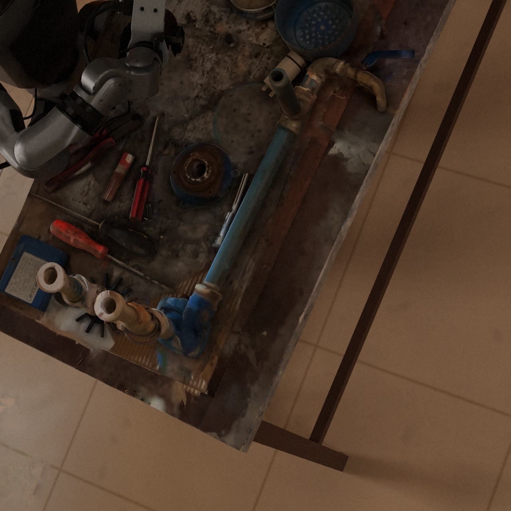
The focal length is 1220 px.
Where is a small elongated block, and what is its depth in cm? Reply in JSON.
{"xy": [125, 162], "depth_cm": 194.2}
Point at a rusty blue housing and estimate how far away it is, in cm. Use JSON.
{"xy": [199, 187], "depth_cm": 187.5}
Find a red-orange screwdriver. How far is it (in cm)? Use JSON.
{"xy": [84, 240], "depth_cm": 191.8}
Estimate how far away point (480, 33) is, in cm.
241.5
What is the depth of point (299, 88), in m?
1.86
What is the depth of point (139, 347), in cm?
187.7
